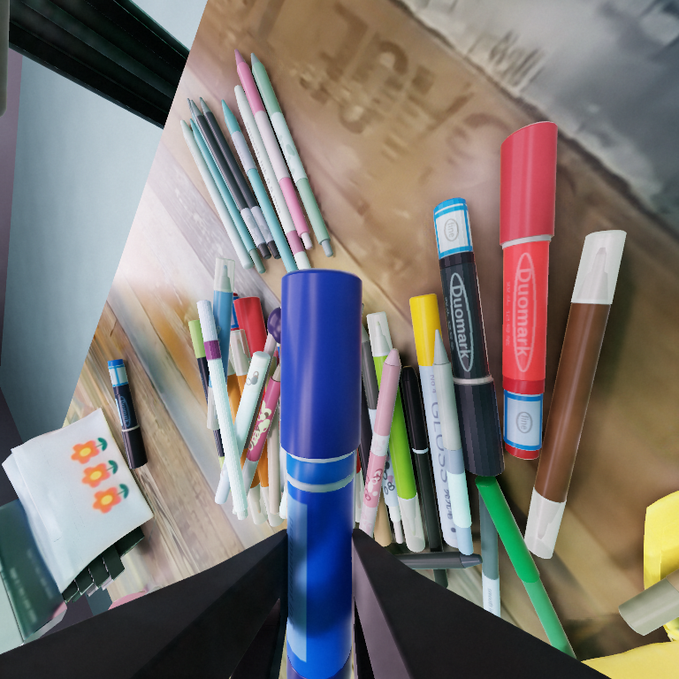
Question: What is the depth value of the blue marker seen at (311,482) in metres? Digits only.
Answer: 0.056

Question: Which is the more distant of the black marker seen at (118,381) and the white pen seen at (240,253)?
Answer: black marker

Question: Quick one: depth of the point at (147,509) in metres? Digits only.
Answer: 0.360

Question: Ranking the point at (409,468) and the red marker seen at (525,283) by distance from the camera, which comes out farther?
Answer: point at (409,468)

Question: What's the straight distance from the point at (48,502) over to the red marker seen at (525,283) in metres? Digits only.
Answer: 0.567

